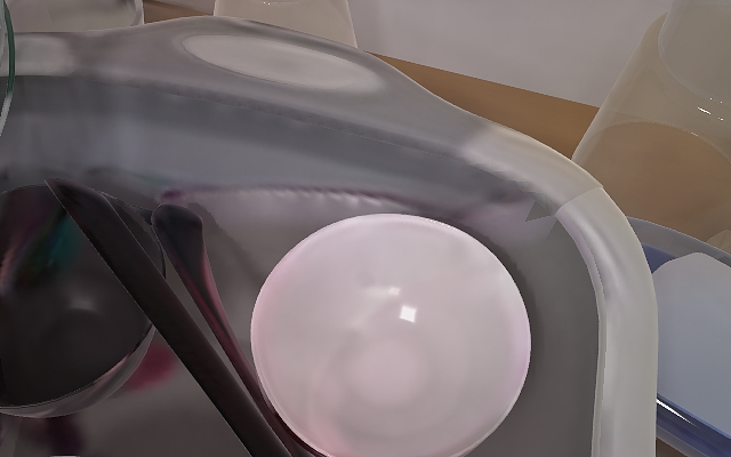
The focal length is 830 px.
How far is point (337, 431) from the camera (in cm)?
26.7
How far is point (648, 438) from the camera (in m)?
0.23
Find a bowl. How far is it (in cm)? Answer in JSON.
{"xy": [386, 336], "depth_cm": 30.0}
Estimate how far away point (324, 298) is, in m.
0.29
